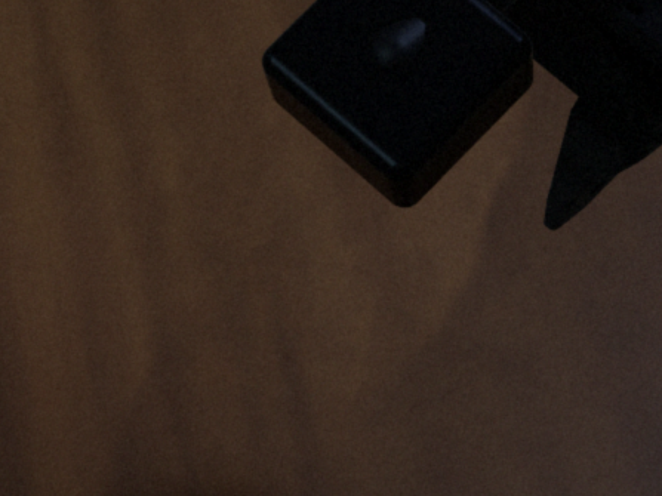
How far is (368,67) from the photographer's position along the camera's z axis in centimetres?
45.4

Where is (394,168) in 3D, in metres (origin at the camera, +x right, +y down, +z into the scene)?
(0.013, -0.016, 0.447)

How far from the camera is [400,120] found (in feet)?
1.474

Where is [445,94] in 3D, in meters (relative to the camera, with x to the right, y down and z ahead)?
(0.023, -0.031, 0.450)

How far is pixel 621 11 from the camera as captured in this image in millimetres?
491

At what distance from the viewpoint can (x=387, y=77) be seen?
45.3 cm

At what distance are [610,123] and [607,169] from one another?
0.061 ft

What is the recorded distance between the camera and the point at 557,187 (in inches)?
21.91

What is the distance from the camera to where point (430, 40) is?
454mm

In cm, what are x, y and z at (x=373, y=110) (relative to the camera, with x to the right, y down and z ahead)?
(0.9, -2.8, 45.1)

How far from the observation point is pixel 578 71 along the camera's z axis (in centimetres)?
50.9

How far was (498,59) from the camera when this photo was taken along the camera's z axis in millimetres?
451

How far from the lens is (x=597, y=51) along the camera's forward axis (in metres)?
0.505
